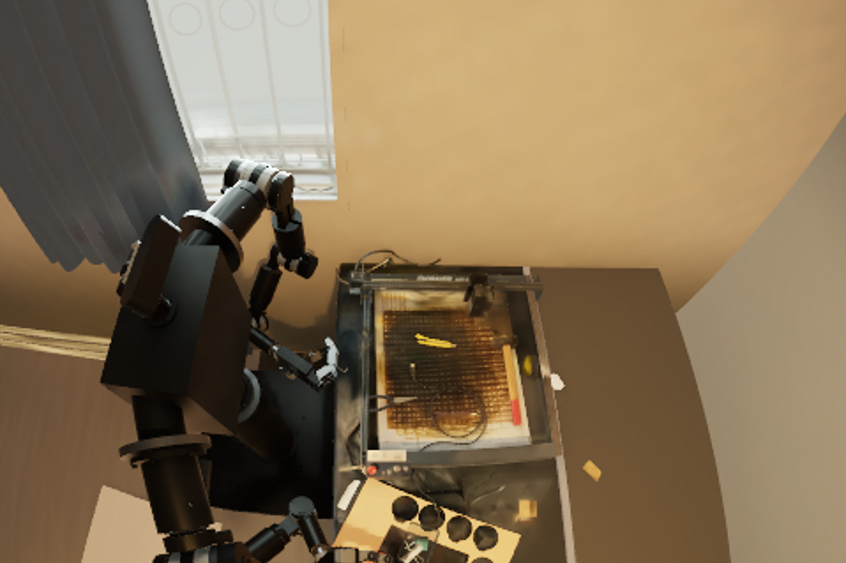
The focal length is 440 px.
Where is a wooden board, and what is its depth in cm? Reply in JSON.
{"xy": [375, 502], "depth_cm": 100.6}
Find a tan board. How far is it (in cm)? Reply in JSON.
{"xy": [433, 532], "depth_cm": 96.3}
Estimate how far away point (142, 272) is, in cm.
51.7
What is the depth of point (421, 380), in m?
1.253
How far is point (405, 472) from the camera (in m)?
1.036
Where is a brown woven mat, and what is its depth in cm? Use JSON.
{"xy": [431, 315], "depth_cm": 138.5}
